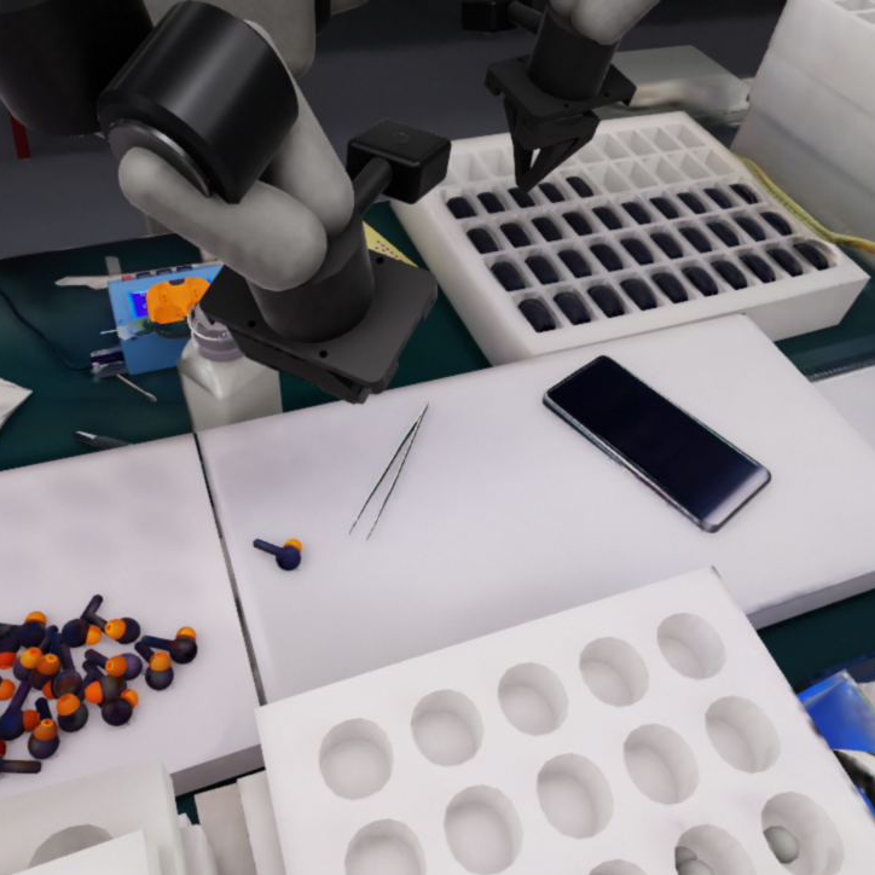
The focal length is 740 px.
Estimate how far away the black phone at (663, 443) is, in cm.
54.7
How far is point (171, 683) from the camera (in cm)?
41.9
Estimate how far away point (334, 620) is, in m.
0.454
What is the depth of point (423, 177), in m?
0.365
